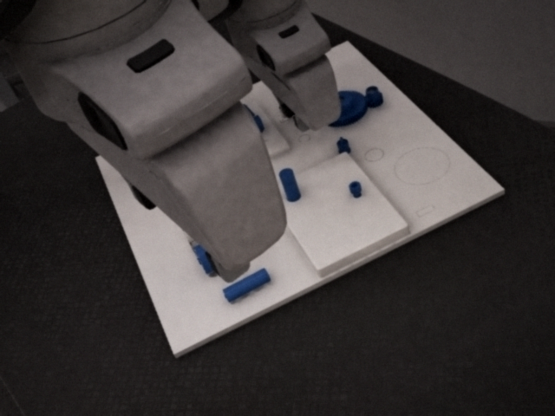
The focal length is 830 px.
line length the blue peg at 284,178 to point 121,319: 0.232 metres.
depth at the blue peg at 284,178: 0.901 metres.
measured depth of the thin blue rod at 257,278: 0.852 metres.
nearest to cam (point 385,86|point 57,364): Point 57,364.
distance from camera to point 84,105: 0.365 metres.
